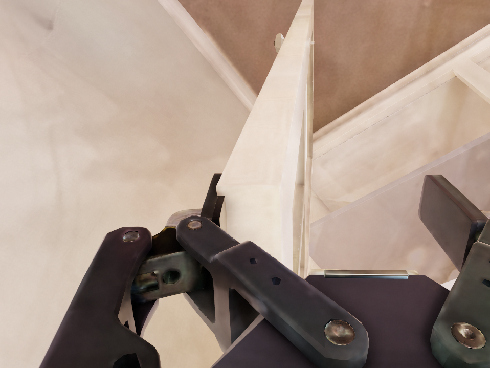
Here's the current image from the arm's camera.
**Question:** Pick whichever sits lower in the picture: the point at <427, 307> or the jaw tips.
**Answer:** the point at <427, 307>

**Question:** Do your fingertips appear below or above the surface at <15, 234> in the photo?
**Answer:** above

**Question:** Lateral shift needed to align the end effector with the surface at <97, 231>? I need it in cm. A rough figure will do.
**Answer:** left 24

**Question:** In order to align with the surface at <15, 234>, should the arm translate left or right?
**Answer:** left

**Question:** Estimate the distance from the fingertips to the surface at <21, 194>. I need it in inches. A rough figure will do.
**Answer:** 15

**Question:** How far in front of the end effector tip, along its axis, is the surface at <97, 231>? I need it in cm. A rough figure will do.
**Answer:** 23

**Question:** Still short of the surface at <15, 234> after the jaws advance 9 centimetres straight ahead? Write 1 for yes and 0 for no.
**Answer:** 1

